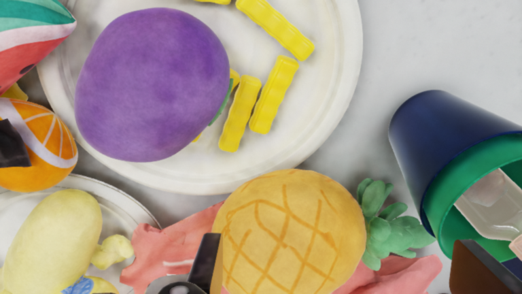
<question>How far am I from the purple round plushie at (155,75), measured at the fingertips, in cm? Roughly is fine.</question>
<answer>11 cm in a straight line.</answer>
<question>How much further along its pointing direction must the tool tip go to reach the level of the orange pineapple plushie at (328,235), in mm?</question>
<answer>About 61 mm, forward only.</answer>
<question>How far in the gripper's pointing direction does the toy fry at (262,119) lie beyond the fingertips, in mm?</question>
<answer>Something like 103 mm.</answer>
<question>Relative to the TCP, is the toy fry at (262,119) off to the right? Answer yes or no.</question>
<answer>no</answer>
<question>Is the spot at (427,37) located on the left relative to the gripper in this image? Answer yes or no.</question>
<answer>no</answer>
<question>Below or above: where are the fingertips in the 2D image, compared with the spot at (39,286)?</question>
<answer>In the 2D image, the fingertips are above the spot at (39,286).</answer>
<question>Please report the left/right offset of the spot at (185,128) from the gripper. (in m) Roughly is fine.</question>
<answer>My estimate is 0.07 m left.</answer>
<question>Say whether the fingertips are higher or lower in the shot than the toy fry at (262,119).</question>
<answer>The fingertips are lower in the shot.</answer>
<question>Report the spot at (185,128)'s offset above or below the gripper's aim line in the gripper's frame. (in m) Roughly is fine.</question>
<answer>Move 0.04 m up.</answer>
